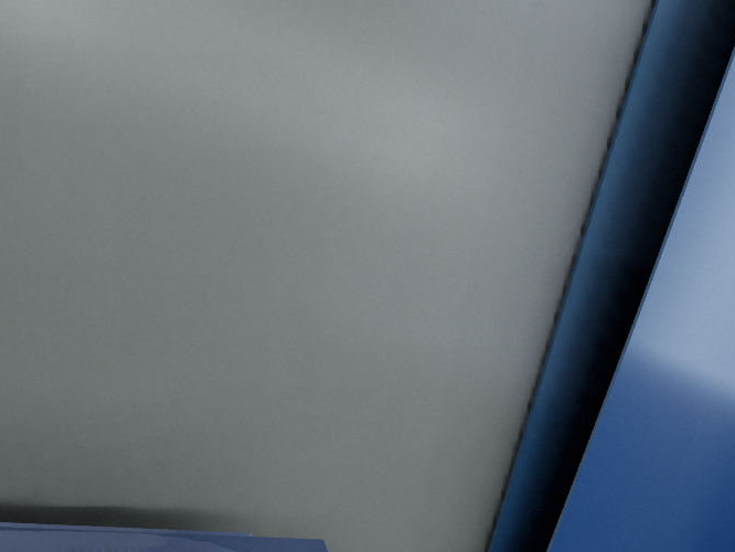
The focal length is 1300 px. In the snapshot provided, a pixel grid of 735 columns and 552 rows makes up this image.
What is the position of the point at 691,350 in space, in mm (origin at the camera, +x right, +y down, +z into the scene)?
(59, 14, 233)

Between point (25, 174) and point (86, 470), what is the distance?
0.122 feet

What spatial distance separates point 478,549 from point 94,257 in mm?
106

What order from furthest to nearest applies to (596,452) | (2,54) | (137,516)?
1. (596,452)
2. (137,516)
3. (2,54)

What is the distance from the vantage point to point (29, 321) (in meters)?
0.143

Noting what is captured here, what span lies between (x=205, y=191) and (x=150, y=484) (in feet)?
0.122

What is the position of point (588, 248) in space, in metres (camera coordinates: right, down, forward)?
(0.039, -0.005, 0.223)

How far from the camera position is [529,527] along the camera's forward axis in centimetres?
23.5

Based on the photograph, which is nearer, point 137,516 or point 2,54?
point 2,54

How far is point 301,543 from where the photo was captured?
0.160m

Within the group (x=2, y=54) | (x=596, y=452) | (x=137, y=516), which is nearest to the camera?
(x=2, y=54)

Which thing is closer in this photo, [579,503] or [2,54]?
[2,54]

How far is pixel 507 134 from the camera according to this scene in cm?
19.9

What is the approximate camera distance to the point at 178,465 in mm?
166

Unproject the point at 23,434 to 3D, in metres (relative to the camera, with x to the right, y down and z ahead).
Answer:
(-0.037, 0.017, 0.147)

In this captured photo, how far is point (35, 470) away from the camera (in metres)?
0.149

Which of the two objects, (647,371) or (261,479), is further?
(647,371)

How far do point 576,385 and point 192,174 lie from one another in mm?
103

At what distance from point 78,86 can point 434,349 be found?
3.11 inches

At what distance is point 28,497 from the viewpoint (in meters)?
0.149

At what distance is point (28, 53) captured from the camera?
0.439ft

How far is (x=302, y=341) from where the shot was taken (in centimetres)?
17.7

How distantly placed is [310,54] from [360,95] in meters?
0.011
